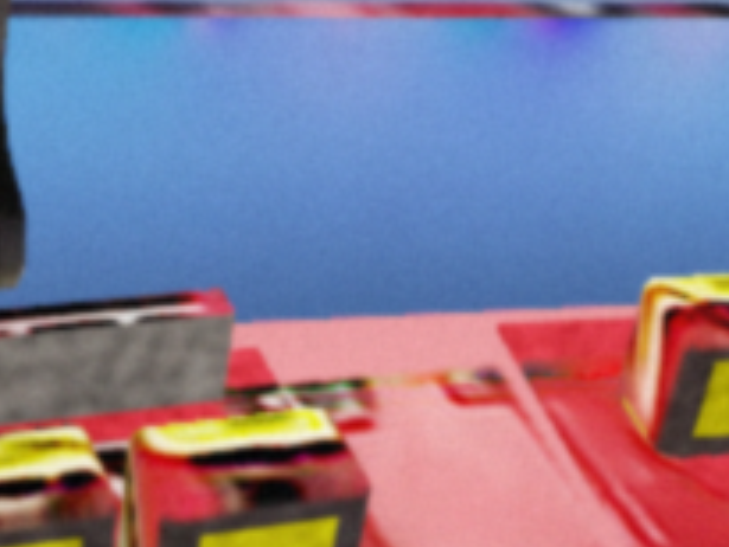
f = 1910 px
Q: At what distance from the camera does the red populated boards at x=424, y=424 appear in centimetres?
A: approx. 39.6cm
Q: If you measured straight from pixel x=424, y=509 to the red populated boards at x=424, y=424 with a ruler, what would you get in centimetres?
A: approx. 2.8cm
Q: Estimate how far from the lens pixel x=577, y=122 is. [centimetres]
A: approx. 42.2cm
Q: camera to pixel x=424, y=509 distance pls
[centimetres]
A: approx. 37.2cm
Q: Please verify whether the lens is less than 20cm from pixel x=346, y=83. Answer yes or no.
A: no
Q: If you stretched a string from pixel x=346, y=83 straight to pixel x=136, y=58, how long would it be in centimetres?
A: approx. 4.5cm
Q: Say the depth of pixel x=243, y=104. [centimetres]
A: approx. 39.6cm
